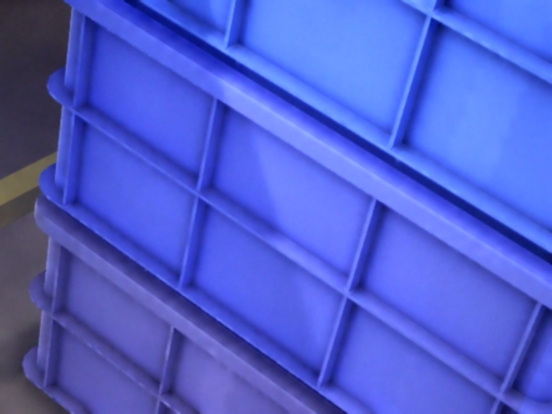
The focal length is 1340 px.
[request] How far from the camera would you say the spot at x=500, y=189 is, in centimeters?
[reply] 83.2
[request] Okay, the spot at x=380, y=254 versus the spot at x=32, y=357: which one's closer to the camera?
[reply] spot at x=380, y=254
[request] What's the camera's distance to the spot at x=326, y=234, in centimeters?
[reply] 94.6
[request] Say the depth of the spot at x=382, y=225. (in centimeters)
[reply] 90.9
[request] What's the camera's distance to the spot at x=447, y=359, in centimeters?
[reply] 90.9
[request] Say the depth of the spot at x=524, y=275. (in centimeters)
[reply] 83.3
